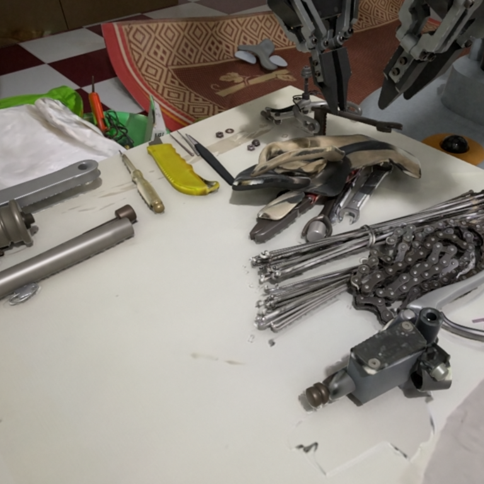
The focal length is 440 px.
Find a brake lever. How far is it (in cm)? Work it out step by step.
Location: (405, 365)
Opposite edges: (401, 310), (452, 379)
Size in pixels = √((452 - 401)² + (379 - 310)²) = 86 px
True size ≈ 6.5 cm
Depth = focal length · true size / size in pixels = 440 · 6.5 / 86 = 33.3 cm
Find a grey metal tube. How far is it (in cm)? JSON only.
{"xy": [75, 249], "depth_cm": 43.3}
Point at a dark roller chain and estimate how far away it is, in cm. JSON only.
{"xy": [449, 270], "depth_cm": 41.2}
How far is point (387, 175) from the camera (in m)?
0.553
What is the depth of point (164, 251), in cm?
45.7
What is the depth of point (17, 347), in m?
0.372
